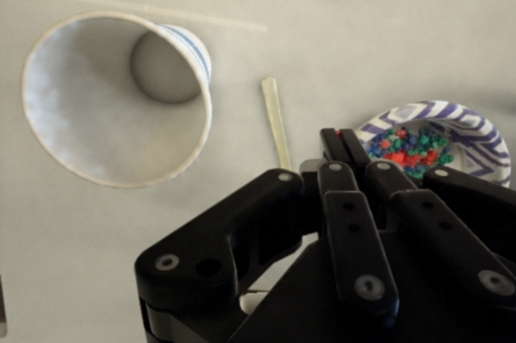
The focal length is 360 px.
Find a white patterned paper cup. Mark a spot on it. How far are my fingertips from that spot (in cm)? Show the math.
Where the fingertips would meet: at (334, 148), depth ≈ 17.2 cm
White patterned paper cup: at (127, 123), depth ≈ 23.6 cm
Forward = object depth − fingertip depth = 23.6 − 17.2 = 6.4 cm
Right of the fingertips ≈ -12.6 cm
Down from the fingertips ≈ -1.2 cm
Total distance = √(forward² + right² + down²) = √(6.4² + (-12.6)² + (-1.2)²) = 14.2 cm
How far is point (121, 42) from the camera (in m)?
0.24
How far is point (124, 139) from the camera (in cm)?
22.2
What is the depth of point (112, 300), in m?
0.35
